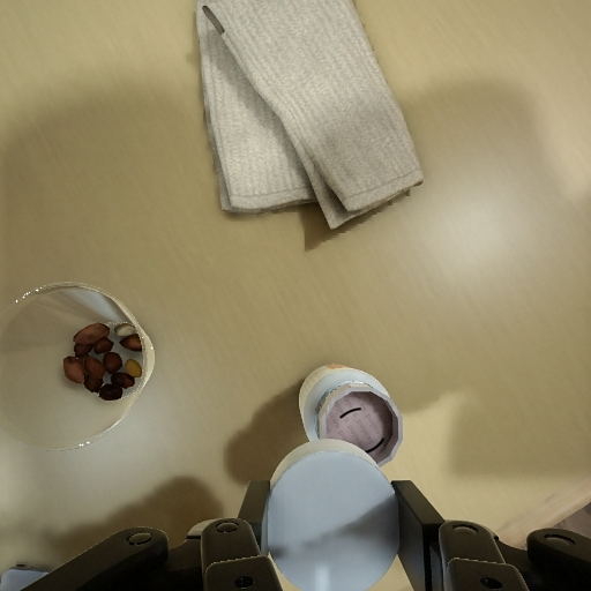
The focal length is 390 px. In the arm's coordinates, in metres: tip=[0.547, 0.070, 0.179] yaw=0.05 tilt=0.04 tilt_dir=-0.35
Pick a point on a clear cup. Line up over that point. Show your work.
Clear cup: at (47, 420)
Where the gripper would land: (306, 427)
Offset right in the picture ≈ -0.150 m
Offset up in the picture ≈ 0.015 m
Picture right, in the arm's axes = (cos(yaw), sin(yaw)) = (cos(0.05), sin(0.05)) = (0.999, 0.050)
Picture up, in the arm's axes = (-sin(yaw), cos(yaw)) = (-0.050, 0.999)
Move = offset right × picture right + offset up × picture up = -0.150 × (0.999, 0.050) + 0.015 × (-0.050, 0.999) = (-0.151, 0.007) m
Target = tip + move = (0.547, 0.070) + (-0.151, 0.007) = (0.396, 0.077) m
Distance to move = √((-0.151)² + 0.007²) = 0.151 m
Lined up before moving (within 0.02 m)? 0.151 ≥ 0.02, so no
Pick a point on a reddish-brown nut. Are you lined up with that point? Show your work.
Reddish-brown nut: at (76, 368)
Where the gripper would land: (306, 427)
Offset right in the picture ≈ -0.151 m
Offset up in the picture ≈ 0.043 m
Picture right, in the arm's axes = (cos(yaw), sin(yaw)) = (cos(0.05), sin(0.05)) = (0.999, 0.050)
Picture up, in the arm's axes = (-sin(yaw), cos(yaw)) = (-0.050, 0.999)
Move = offset right × picture right + offset up × picture up = -0.151 × (0.999, 0.050) + 0.043 × (-0.050, 0.999) = (-0.153, 0.035) m
Target = tip + move = (0.547, 0.070) + (-0.153, 0.035) = (0.394, 0.105) m
Distance to move = √((-0.153)² + 0.035²) = 0.157 m
Lined up (within 0.02 m)? 0.157 ≥ 0.02, so no
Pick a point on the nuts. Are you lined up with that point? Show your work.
Nuts: at (90, 339)
Where the gripper would land: (306, 427)
Offset right in the picture ≈ -0.145 m
Offset up in the picture ≈ 0.061 m
Picture right, in the arm's axes = (cos(yaw), sin(yaw)) = (cos(0.05), sin(0.05)) = (0.999, 0.050)
Picture up, in the arm's axes = (-sin(yaw), cos(yaw)) = (-0.050, 0.999)
Move = offset right × picture right + offset up × picture up = -0.145 × (0.999, 0.050) + 0.061 × (-0.050, 0.999) = (-0.148, 0.054) m
Target = tip + move = (0.547, 0.070) + (-0.148, 0.054) = (0.399, 0.124) m
Distance to move = √((-0.148)² + 0.054²) = 0.158 m
Lined up (within 0.02 m)? 0.158 ≥ 0.02, so no
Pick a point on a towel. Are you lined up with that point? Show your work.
Towel: at (342, 114)
Where the gripper would land: (306, 427)
Offset right in the picture ≈ 0.025 m
Offset up in the picture ≈ 0.216 m
Picture right, in the arm's axes = (cos(yaw), sin(yaw)) = (cos(0.05), sin(0.05)) = (0.999, 0.050)
Picture up, in the arm's axes = (-sin(yaw), cos(yaw)) = (-0.050, 0.999)
Move = offset right × picture right + offset up × picture up = 0.025 × (0.999, 0.050) + 0.216 × (-0.050, 0.999) = (0.014, 0.217) m
Target = tip + move = (0.547, 0.070) + (0.014, 0.217) = (0.561, 0.287) m
Distance to move = √(0.014² + 0.217²) = 0.217 m
Lined up (within 0.02 m)? 0.217 ≥ 0.02, so no
